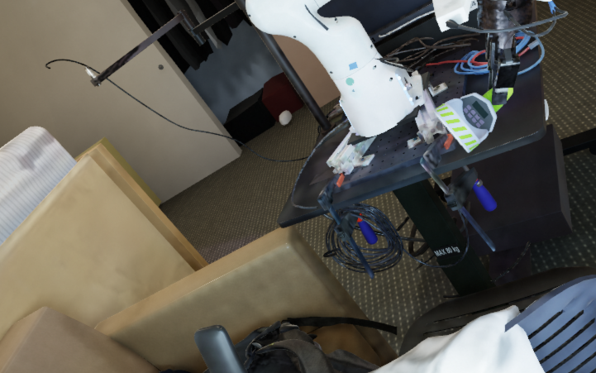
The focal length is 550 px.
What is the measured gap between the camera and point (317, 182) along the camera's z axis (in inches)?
51.21

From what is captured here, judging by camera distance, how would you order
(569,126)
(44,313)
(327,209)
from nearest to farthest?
(327,209), (44,313), (569,126)

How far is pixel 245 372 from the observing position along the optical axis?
2.357 feet

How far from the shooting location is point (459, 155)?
1021 millimetres

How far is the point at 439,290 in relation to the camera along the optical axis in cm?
180.3

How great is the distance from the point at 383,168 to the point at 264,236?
375 millimetres

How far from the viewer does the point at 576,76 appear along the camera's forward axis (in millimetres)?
2398

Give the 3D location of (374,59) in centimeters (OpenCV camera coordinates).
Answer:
(15.4, -25.7, 111.4)

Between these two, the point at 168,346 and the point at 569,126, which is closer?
the point at 168,346

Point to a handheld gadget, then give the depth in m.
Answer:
[474,122], 0.897 m

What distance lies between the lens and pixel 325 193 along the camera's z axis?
1.132m

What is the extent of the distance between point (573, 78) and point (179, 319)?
1.982 meters

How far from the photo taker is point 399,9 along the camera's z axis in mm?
1484

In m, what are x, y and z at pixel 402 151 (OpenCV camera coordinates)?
(0.216, -0.072, 1.139)

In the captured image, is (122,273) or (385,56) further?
(122,273)

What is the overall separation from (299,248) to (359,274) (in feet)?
2.936

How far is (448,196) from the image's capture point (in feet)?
3.370

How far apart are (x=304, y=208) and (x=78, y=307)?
84.4 cm
